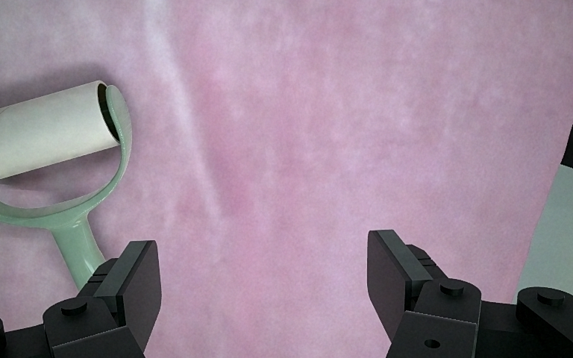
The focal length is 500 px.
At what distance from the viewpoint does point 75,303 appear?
0.102 metres

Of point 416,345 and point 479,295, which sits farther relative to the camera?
point 479,295

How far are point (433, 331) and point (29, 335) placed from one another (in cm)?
8.0

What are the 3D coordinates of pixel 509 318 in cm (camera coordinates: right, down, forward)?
(4.7, 2.9, 10.5)

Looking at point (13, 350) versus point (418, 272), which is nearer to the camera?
point (13, 350)

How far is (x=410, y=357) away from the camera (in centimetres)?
7.6

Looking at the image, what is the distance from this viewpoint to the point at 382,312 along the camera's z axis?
13.7 centimetres

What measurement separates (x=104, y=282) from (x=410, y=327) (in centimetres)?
7.2

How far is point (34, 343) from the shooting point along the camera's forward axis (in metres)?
0.100

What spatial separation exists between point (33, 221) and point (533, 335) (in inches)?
12.19

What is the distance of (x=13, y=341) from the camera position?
10.1 cm

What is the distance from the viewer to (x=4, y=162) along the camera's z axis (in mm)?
317

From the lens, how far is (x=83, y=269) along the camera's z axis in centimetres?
33.5

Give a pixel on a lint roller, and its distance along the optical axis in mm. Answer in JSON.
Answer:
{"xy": [100, 114], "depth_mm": 312}

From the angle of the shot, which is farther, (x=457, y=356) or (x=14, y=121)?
(x=14, y=121)

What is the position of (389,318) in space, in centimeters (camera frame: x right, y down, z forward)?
(2.7, 3.6, 13.0)

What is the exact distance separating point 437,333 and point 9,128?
308mm

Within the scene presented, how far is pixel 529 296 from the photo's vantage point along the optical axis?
0.340 feet
